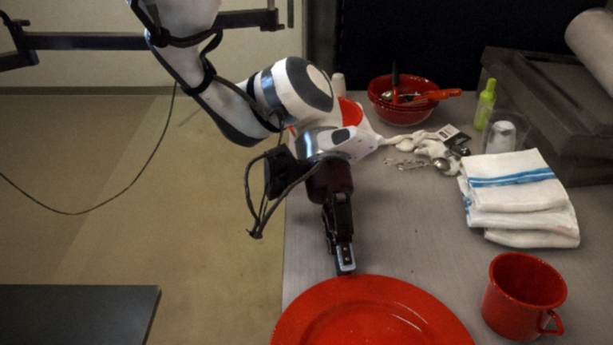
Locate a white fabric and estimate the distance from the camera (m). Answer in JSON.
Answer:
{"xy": [428, 149], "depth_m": 0.913}

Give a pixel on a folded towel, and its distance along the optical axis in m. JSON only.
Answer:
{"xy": [565, 227], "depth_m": 0.693}

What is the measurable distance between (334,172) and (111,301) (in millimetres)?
424

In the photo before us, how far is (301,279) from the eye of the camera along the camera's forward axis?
665 mm

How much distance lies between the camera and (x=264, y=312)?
5.576 feet

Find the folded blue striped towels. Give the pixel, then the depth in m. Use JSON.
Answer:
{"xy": [528, 179], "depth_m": 0.765}

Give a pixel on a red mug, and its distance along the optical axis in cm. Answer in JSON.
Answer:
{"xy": [506, 303], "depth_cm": 55.0}

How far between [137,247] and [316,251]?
1.490m

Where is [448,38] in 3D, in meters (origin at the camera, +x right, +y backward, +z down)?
(0.355, -1.118, -0.335)

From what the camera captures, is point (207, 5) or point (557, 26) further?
point (557, 26)

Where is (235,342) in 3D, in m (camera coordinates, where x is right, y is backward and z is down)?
(-0.256, -1.599, 0.607)

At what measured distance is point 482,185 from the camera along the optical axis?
30.40 inches

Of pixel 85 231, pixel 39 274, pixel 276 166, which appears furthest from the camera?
pixel 85 231

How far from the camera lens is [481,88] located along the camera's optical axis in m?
1.109

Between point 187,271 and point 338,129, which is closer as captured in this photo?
point 338,129

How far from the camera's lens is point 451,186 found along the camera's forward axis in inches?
33.29

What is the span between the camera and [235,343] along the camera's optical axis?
1596mm

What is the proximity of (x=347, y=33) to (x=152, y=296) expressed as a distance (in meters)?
0.751

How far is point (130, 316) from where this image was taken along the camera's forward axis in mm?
710

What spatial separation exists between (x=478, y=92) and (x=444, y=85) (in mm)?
99

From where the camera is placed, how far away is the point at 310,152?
69.2 centimetres
